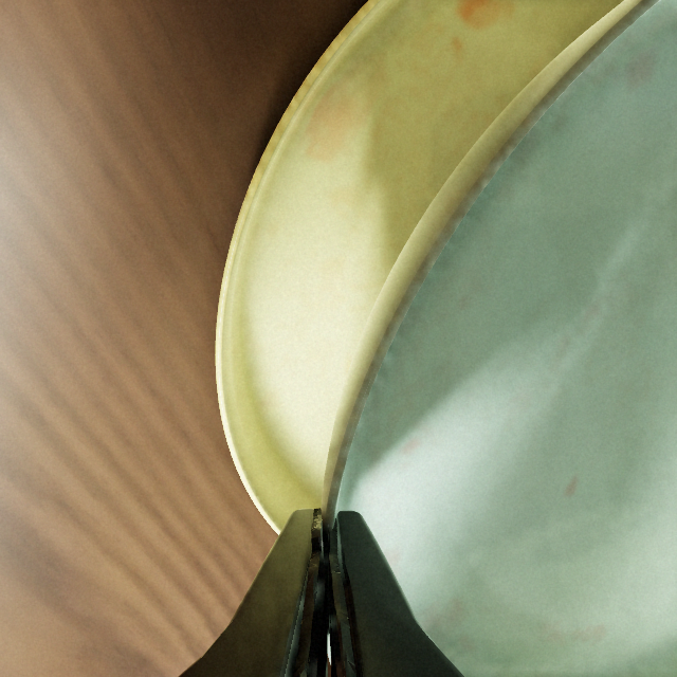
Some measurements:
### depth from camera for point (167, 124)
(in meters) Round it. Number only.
0.12

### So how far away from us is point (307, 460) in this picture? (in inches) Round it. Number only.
7

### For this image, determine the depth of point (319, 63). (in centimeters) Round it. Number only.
11

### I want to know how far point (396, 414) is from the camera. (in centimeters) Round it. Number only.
11

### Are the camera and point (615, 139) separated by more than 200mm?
nope

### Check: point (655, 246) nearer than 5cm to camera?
nope

